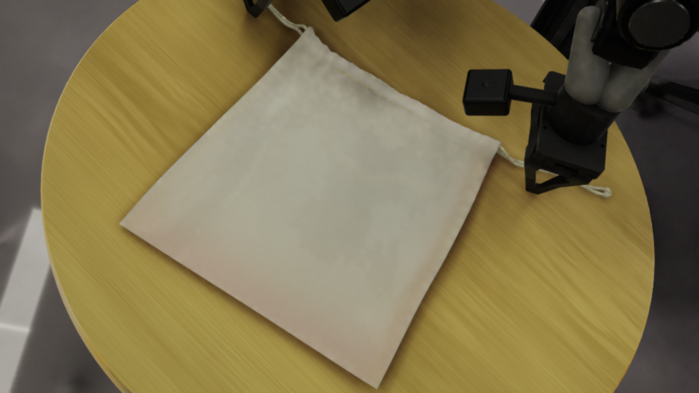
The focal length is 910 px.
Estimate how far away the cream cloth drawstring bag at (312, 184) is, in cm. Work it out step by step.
True span ~ 25.7 cm
Edge pixels: (215, 122), (440, 267)
Span in the image = sqrt((440 - 215)**2 + (267 - 122)**2) = 268 px
Distance from the camera = focal length * true span / span in the image = 910 * 25.7 / 268 = 87.3 cm
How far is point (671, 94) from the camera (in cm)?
195.8
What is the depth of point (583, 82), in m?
0.79
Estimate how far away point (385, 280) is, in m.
0.83
